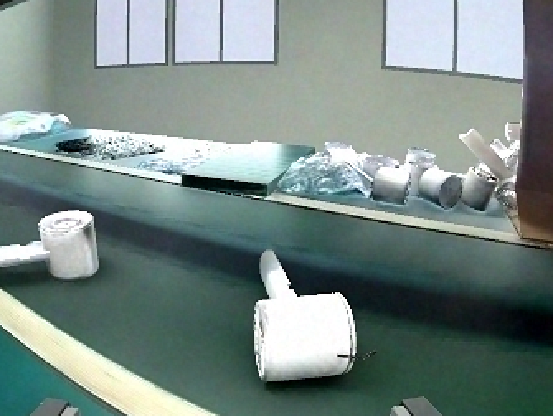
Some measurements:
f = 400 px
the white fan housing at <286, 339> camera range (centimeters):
23.6
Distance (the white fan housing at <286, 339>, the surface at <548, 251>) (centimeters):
43.5
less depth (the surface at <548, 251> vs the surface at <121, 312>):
surface at <121, 312>
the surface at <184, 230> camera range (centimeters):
50.9
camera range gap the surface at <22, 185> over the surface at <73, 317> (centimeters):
34.4
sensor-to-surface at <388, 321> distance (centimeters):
33.5
